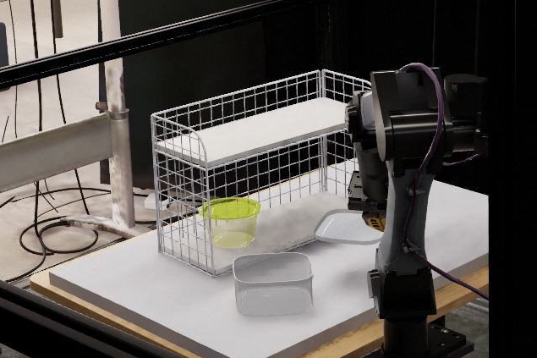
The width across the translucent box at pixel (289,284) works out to 0.12 m.
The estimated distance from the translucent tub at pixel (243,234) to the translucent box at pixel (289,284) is 0.26 m.
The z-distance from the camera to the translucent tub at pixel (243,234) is 2.35 m.
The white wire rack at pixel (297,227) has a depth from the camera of 2.44 m.
